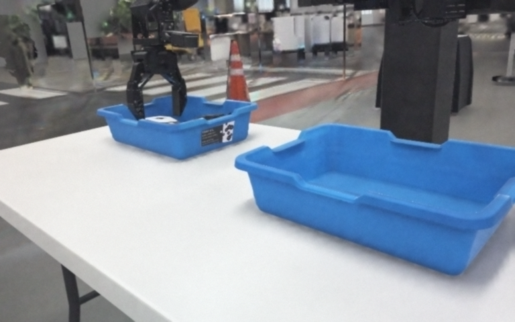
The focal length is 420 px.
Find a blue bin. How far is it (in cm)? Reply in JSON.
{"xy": [350, 170], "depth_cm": 68.8}
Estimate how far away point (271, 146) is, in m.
0.887
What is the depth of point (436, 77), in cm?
108.7
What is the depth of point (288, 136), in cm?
95.5
